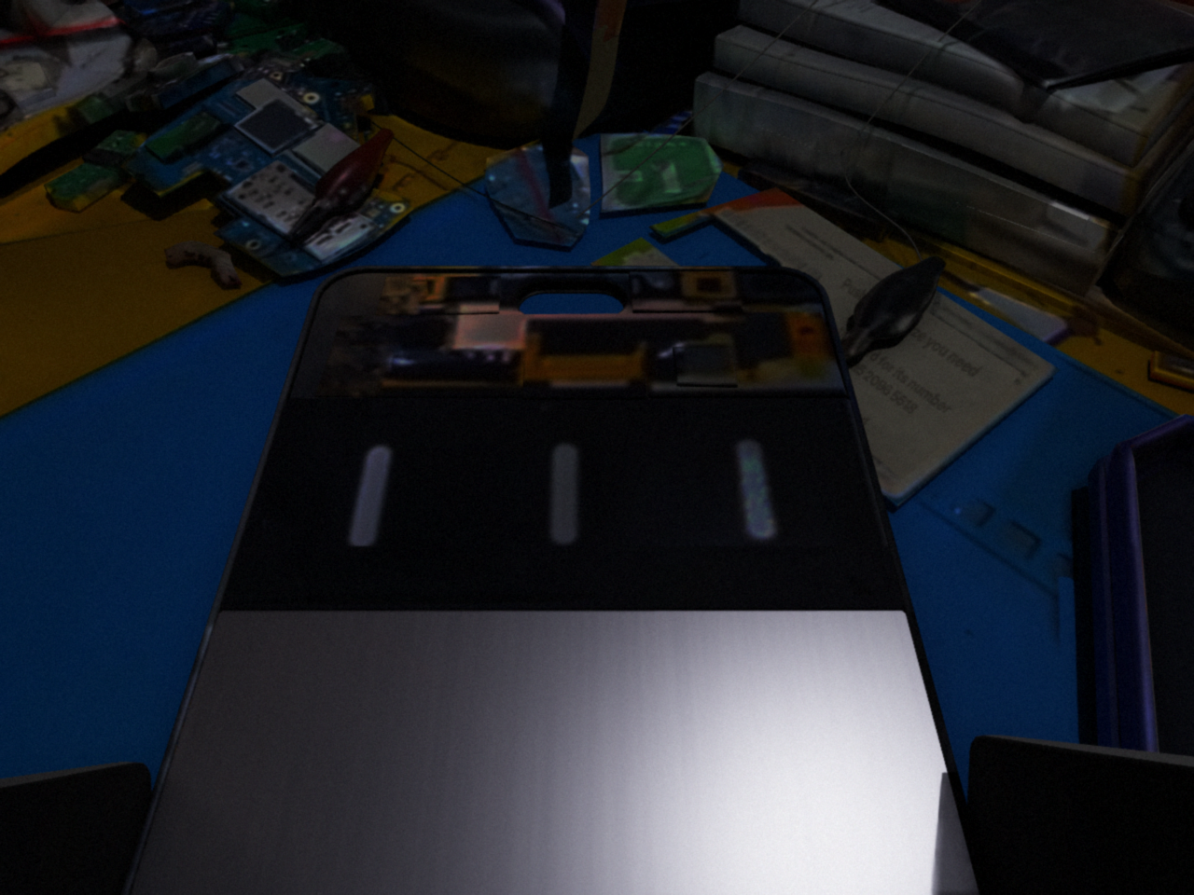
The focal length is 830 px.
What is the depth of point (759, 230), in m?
0.193
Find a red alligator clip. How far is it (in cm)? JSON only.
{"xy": [354, 172], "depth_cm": 19.1}
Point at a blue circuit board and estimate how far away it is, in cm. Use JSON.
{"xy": [264, 145], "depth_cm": 20.2}
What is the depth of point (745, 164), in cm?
21.8
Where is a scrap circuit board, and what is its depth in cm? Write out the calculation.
Location: (175, 90)
Opposite edges: (129, 110), (239, 56)
Apparent size = sqrt((239 - 129)^2 + (110 - 56)^2) = 123 px
Real size: about 3.2 cm
Depth = focal length * real size / apparent size = 830 * 3.2 / 123 = 21.6 cm
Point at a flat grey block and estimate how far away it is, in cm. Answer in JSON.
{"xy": [919, 102], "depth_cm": 17.8}
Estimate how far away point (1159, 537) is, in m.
0.137
